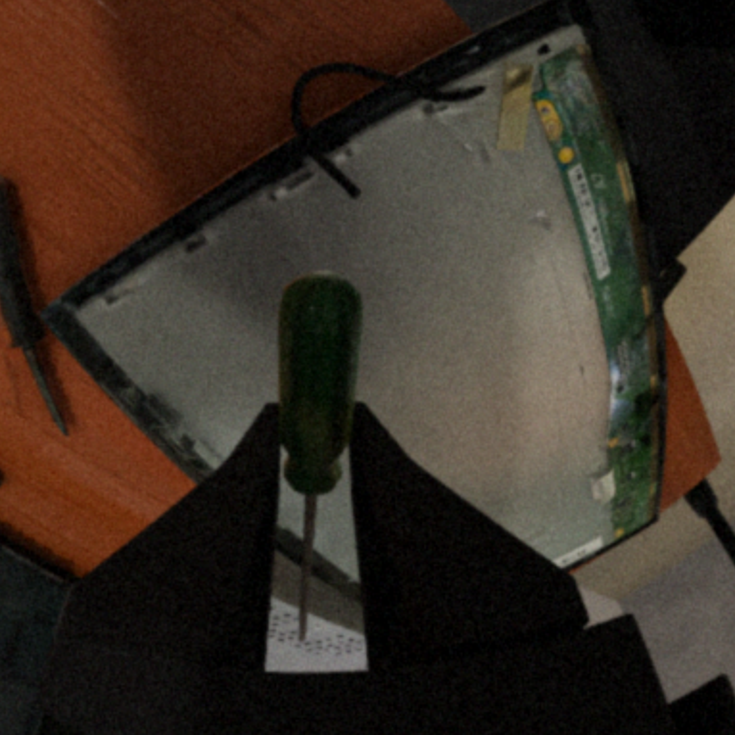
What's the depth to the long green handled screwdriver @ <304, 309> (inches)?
Its depth is about 3.5 in.
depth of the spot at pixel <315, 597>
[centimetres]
It's about 29.7 cm away.
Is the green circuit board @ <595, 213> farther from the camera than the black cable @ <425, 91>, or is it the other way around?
The green circuit board is the farther one.
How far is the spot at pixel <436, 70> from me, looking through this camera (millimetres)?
Approximately 123 mm.
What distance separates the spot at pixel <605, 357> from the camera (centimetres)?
That's 20.0 cm.
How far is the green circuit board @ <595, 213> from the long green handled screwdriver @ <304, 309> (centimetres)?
Roughly 12.5 cm.
